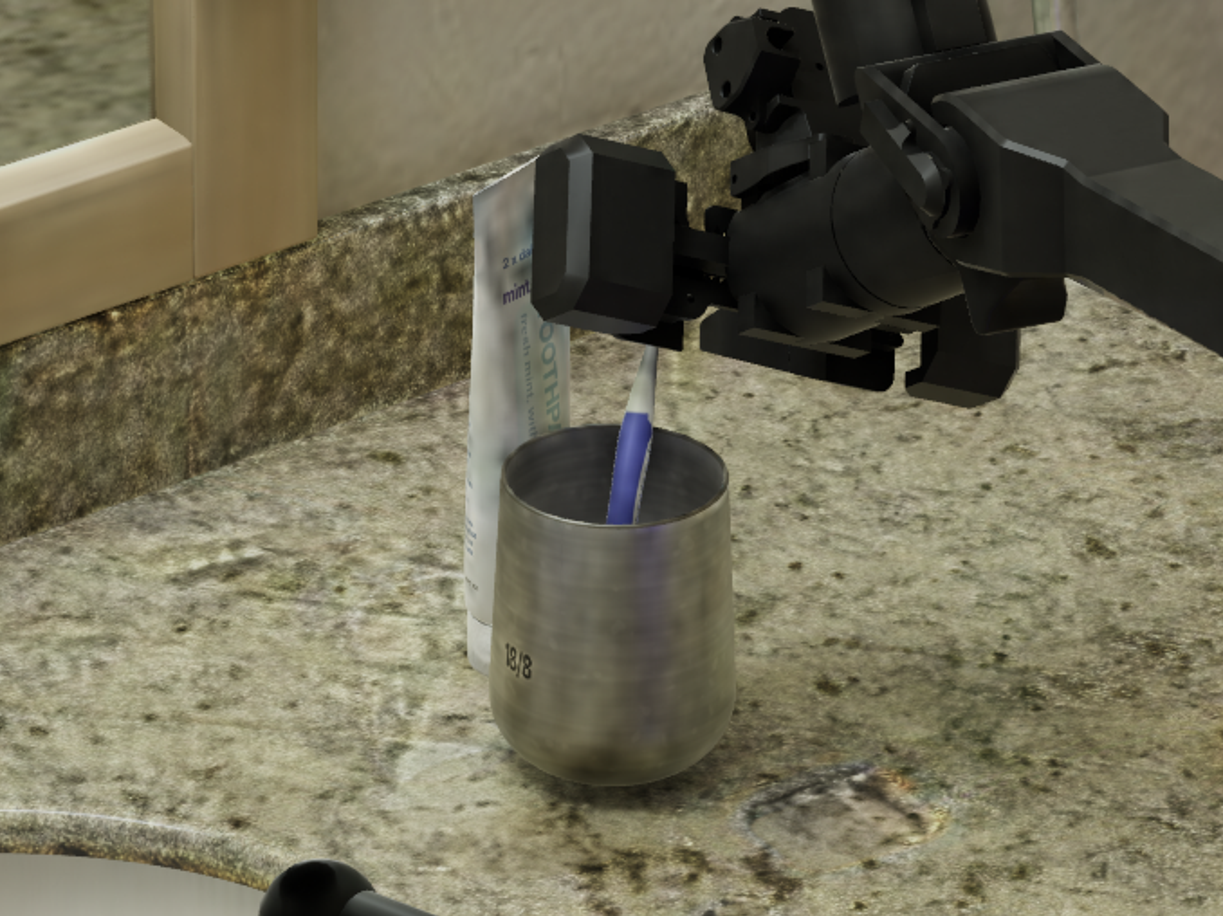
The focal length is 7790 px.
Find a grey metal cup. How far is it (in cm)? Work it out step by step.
Location: (610, 700)
Endpoints: (612, 424), (612, 785)
Size in pixels = 785 - 424 = 361 px
True size ≈ 12.8 cm
Depth = focal length * true size / size in pixels = 7790 * 12.8 / 361 = 276.2 cm
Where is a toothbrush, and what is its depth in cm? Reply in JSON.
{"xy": [639, 435], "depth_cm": 270.9}
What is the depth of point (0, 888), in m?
2.727
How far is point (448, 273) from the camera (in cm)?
296.8
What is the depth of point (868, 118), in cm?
252.6
